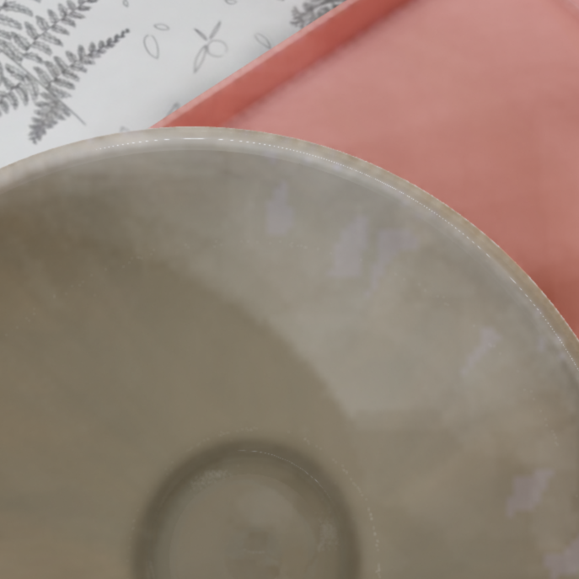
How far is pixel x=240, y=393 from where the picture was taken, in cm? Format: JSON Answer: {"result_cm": 13.8}
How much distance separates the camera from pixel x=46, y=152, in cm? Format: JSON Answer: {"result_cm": 7.2}
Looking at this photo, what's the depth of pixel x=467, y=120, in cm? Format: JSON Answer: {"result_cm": 20.9}
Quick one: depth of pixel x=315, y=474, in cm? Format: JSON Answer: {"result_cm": 15.1}
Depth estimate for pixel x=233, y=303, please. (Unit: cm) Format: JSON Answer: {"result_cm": 10.8}
